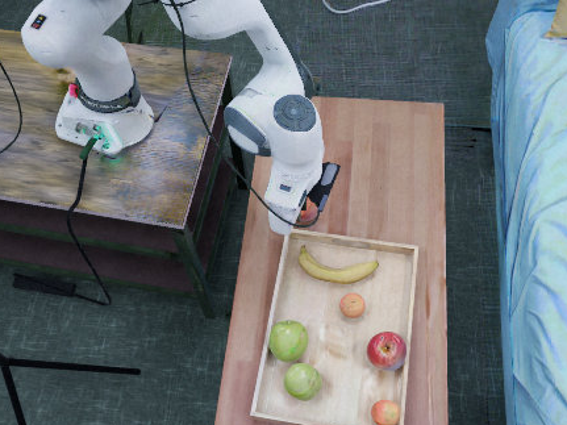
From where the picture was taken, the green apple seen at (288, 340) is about 124 cm away.
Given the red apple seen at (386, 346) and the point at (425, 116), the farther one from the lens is the point at (425, 116).
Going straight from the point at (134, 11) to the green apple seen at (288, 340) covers 174 cm.
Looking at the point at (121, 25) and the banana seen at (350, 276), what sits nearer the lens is the banana seen at (350, 276).
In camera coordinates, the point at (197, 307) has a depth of 188 cm.
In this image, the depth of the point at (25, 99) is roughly 153 cm.
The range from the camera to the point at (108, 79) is 128 cm.
